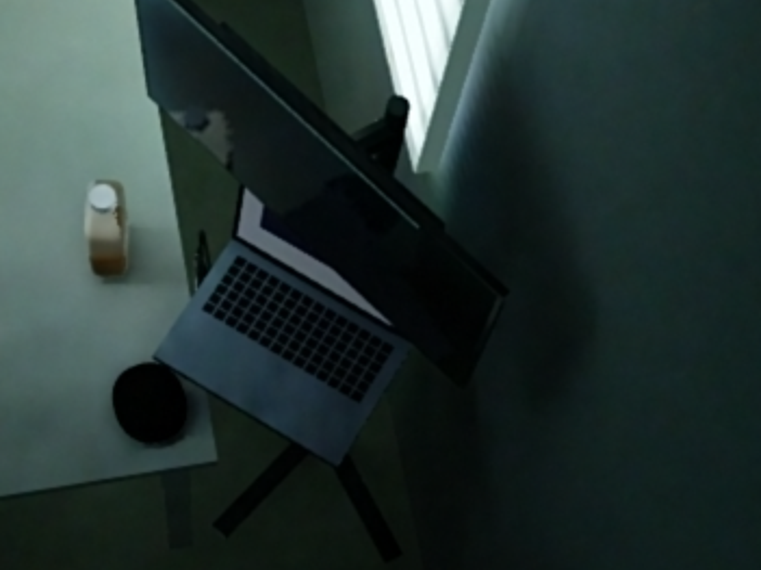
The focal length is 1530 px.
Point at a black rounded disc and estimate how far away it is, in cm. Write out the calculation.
Pixel: (157, 404)
Edge pixels: (149, 361), (149, 442)
Size in pixels = 442 − 361 = 81 px
Physical size ≈ 13.3 cm
Depth = focal length × physical size ÷ size in pixels = 1530 × 13.3 ÷ 81 = 251.2 cm
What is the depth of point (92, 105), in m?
2.67
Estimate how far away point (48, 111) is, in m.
2.65
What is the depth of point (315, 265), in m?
2.38
